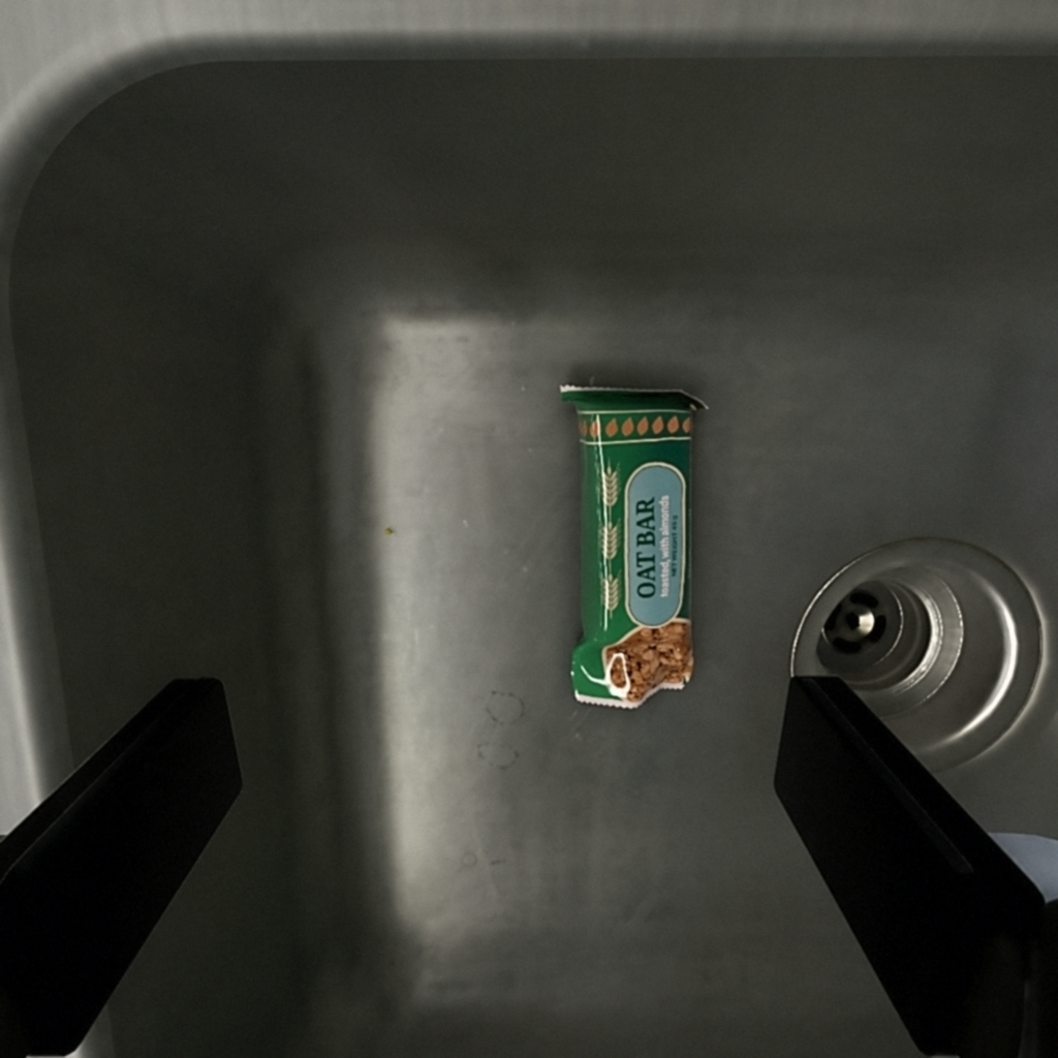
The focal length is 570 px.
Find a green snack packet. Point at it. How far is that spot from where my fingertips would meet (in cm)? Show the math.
Where the fingertips would meet: pixel (511, 682), depth ≈ 10.1 cm
Green snack packet: pixel (642, 661), depth ≈ 24.0 cm
Forward = object depth − fingertip depth = 24.0 − 10.1 = 13.9 cm
Right of the fingertips ≈ 5.1 cm
Down from the fingertips ≈ 2.9 cm
Distance = √(forward² + right² + down²) = √(13.9² + 5.1² + 2.9²) = 15.1 cm
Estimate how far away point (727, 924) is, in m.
0.272
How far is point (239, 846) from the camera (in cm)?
20.3
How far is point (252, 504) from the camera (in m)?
0.208
